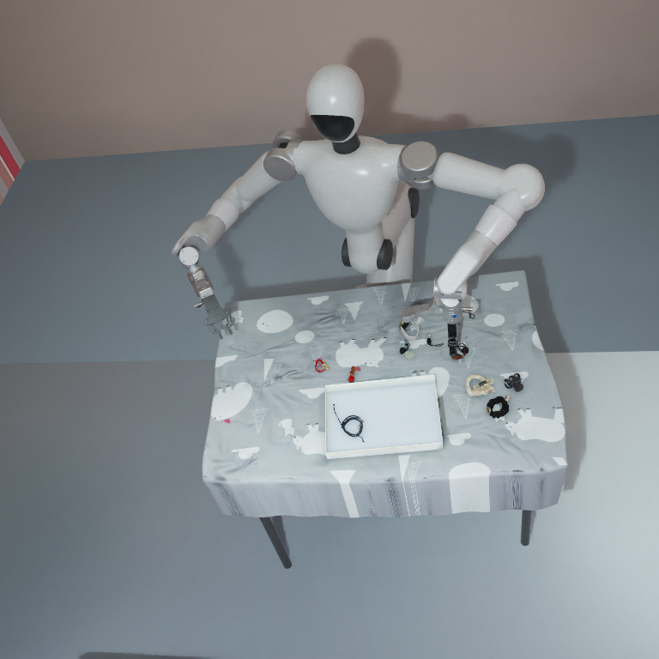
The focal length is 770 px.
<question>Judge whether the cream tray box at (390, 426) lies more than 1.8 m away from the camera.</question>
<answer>yes</answer>
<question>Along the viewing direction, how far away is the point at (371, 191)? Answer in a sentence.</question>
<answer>The depth is 2.27 m.</answer>
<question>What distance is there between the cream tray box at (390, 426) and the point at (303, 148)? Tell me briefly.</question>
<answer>Around 0.87 m, point to point.</answer>
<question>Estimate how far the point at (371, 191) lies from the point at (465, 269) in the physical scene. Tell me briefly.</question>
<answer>Around 0.38 m, point to point.</answer>
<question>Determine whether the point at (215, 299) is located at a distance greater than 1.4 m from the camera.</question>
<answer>yes</answer>
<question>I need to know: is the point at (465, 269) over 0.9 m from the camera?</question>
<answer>yes</answer>
